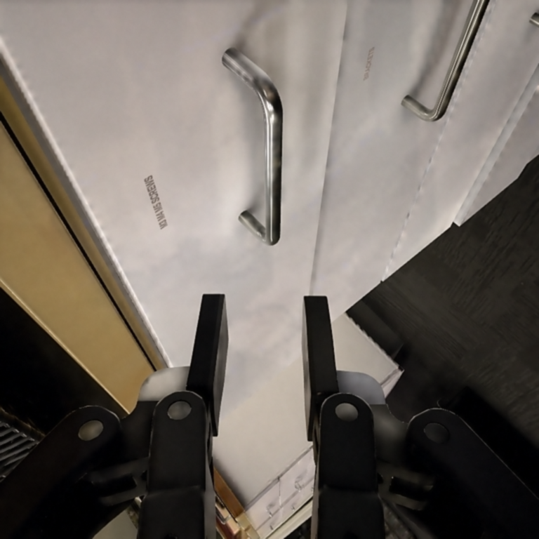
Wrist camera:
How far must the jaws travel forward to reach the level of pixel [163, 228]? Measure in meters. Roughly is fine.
Approx. 0.08 meters.
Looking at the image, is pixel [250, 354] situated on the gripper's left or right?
Hmm, left.
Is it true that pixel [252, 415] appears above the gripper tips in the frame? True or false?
False.
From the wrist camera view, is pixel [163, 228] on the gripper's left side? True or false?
true
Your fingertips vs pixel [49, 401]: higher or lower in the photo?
The fingertips are higher in the photo.
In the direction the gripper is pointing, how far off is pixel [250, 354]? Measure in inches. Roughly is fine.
Close to 8 inches.
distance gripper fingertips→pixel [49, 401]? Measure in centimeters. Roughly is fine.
About 23 centimeters straight-line.
